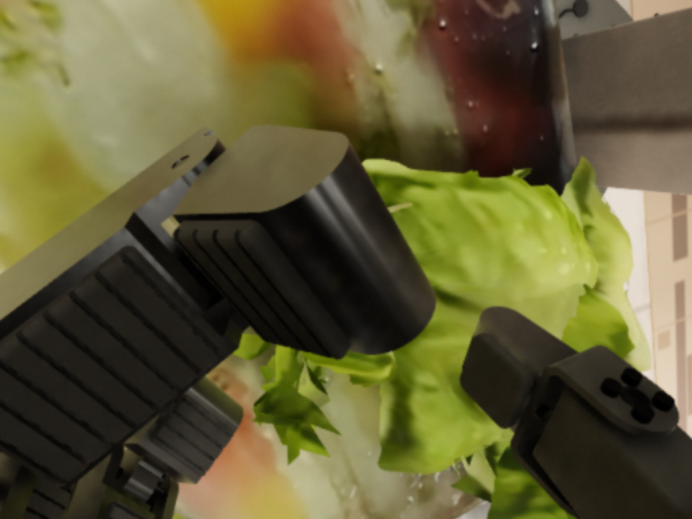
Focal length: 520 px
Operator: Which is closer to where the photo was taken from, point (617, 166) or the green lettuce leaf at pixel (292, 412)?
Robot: the green lettuce leaf at pixel (292, 412)
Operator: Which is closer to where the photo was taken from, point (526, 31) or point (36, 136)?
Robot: point (36, 136)
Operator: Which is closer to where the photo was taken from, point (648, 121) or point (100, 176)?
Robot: point (100, 176)
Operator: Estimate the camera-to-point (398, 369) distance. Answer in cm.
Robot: Roughly 18.7 centimeters from the viewpoint.
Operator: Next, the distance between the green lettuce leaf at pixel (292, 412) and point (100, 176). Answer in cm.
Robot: About 10.8 centimeters.
